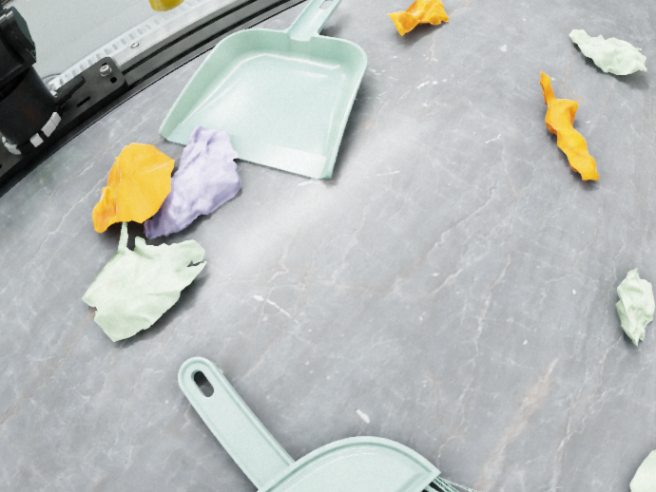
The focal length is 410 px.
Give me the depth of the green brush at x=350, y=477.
around 18.2 centimeters

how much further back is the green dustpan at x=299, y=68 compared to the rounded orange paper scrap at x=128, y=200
around 6.8 centimeters

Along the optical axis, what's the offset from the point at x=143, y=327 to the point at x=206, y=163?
around 4.3 centimeters

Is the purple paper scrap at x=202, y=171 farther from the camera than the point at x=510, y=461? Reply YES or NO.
YES

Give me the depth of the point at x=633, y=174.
around 25.0 centimeters

